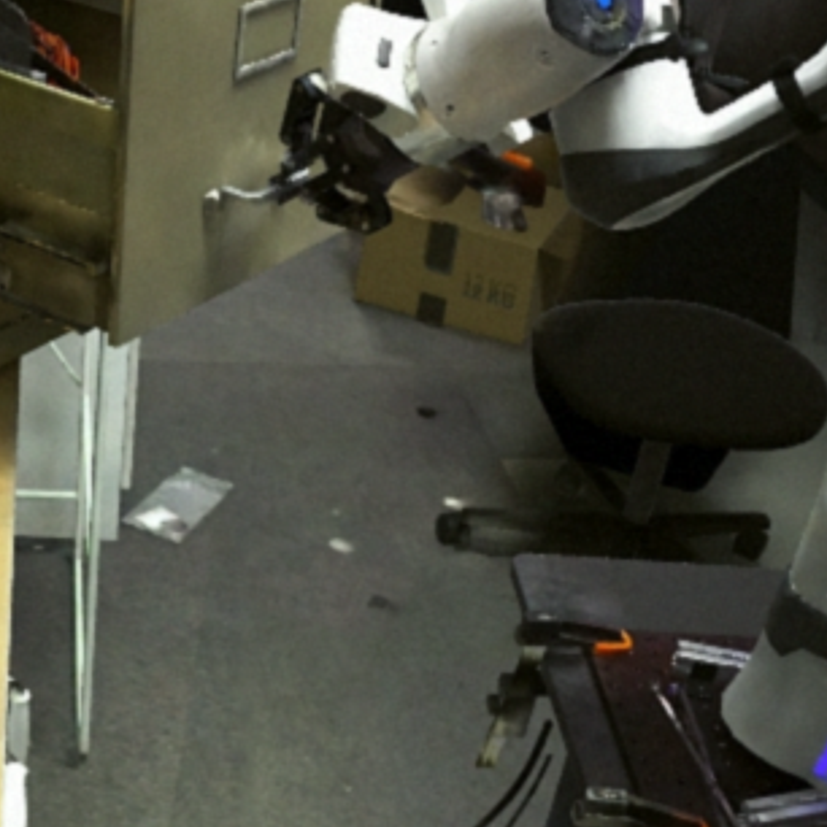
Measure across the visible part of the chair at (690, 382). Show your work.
True size ≈ 49.8 cm
Endpoints: (545, 313), (810, 439)
Size in the image = √((810 − 545)² + (439 − 313)²) = 293 px
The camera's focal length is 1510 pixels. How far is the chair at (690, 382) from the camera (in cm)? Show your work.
Distance from the camera = focal length × true size ÷ size in the image = 1510 × 49.8 ÷ 293 = 256.6 cm
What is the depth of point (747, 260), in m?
2.70
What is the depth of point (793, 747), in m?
1.23
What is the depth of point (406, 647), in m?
2.60
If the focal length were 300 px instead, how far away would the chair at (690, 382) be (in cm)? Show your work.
Distance from the camera = focal length × true size ÷ size in the image = 300 × 49.8 ÷ 293 = 51.0 cm
